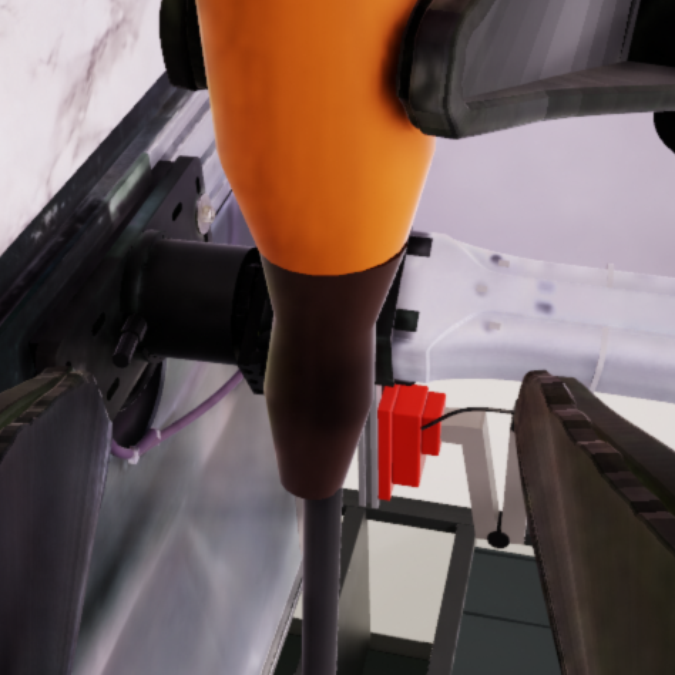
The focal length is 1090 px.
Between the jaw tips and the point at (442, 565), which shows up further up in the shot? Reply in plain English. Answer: In the shot, the jaw tips appear further up.
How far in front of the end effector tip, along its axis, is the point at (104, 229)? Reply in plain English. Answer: Along where the gripper points, the separation between its tips and the point at (104, 229) is 29.4 cm.
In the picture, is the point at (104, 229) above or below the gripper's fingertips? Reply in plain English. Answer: In the picture, the point at (104, 229) is above the gripper's fingertips.
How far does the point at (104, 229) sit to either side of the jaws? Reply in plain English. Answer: Measured sideways from the fingers, the position of the point at (104, 229) is 9.5 cm left.
